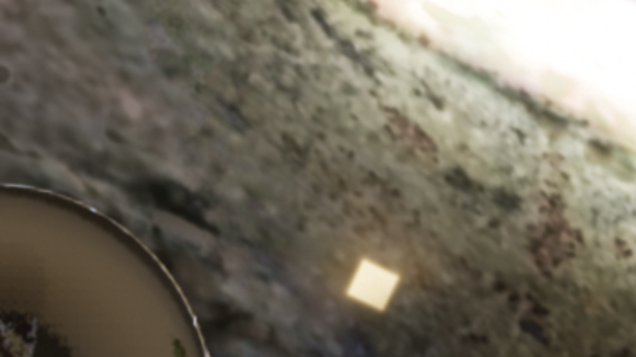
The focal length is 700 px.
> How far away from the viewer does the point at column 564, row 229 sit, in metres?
About 0.263 metres from the camera.
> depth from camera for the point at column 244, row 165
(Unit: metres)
I'd say 0.257 metres.
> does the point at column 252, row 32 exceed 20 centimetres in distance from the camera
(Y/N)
Y.
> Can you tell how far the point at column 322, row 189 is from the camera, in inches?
Roughly 10.1 inches from the viewpoint.
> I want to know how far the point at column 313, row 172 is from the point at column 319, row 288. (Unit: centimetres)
Straight line: 4.3 centimetres.
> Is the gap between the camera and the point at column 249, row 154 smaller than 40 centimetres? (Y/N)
Y.
